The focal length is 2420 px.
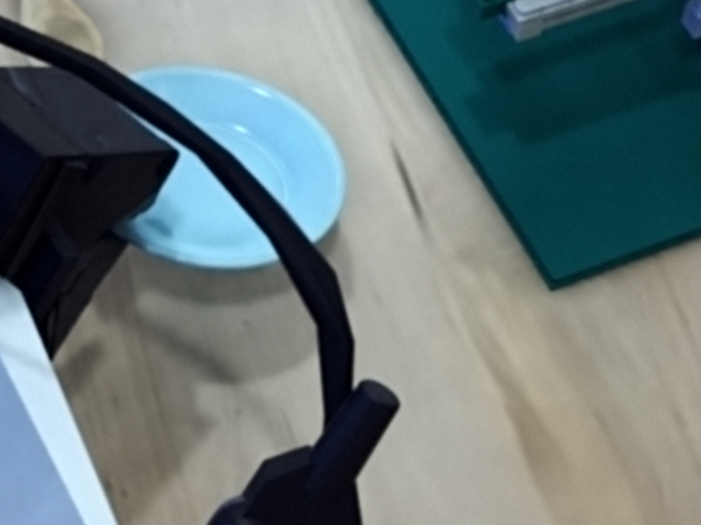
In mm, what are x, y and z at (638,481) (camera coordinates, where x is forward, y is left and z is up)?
(680, -81, -61)

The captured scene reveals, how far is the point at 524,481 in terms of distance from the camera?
0.678 m

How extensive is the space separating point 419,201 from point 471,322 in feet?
0.150

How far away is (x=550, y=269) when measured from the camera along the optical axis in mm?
716

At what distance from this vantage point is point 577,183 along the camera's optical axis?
0.735 meters

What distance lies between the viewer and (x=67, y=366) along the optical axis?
0.690 m

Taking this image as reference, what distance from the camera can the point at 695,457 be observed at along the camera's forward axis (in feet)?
2.250

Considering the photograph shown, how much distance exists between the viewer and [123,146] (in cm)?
57.9

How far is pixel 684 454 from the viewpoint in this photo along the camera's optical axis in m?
0.686

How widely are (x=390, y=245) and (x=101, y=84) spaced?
0.290m

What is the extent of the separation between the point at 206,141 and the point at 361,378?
261 millimetres

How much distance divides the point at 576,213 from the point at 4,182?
248mm

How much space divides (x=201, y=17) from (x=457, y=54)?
83 millimetres

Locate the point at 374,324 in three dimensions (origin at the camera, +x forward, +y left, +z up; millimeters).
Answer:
(705, -7, -18)

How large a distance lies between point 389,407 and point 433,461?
243 mm

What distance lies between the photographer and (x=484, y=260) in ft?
2.366

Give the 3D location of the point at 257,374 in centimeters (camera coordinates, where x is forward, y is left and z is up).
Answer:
(69.3, 2.7, -3.2)

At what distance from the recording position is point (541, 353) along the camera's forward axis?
703 millimetres
